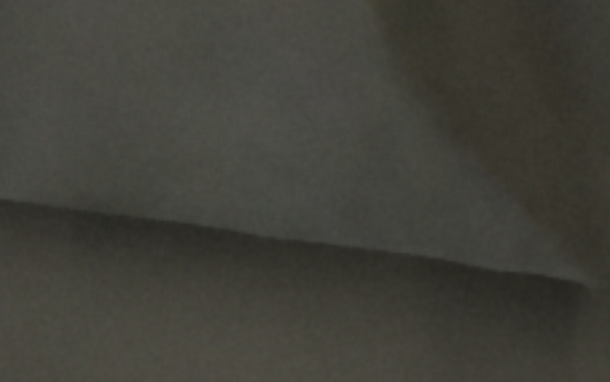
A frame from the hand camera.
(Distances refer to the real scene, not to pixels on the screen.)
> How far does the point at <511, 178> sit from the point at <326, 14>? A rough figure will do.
3 centimetres
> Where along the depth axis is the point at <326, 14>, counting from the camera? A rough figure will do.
19 centimetres
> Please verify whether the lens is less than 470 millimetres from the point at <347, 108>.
yes
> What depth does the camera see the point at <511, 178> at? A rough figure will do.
20 centimetres
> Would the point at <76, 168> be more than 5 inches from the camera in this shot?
yes
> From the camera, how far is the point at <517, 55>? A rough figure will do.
22 centimetres
